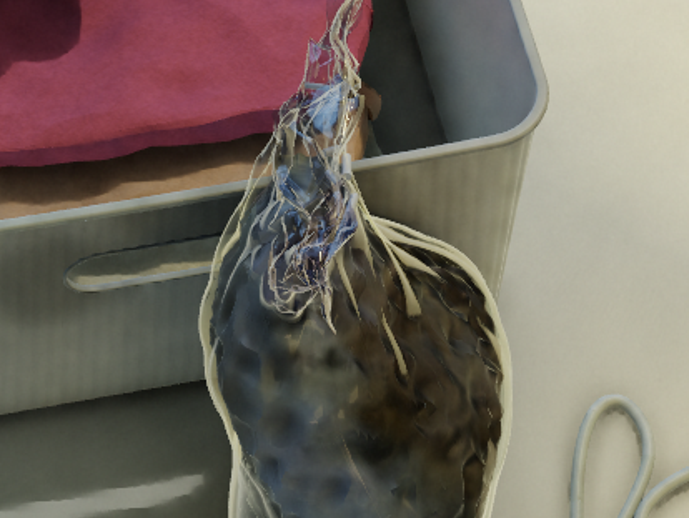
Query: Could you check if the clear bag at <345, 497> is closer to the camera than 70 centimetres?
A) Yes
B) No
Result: B
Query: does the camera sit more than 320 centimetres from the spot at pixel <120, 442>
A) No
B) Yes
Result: A
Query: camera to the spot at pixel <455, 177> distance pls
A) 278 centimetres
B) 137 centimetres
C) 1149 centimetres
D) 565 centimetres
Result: B
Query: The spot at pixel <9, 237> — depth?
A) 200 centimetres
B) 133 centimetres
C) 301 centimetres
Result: B
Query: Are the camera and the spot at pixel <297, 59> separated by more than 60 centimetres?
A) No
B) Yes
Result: B
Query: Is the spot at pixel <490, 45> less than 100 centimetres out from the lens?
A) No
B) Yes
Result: A
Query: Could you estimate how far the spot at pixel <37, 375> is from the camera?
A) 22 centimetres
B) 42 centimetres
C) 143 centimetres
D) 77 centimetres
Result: C
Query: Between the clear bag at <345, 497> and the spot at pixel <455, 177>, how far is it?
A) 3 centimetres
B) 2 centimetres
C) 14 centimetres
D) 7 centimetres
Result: C
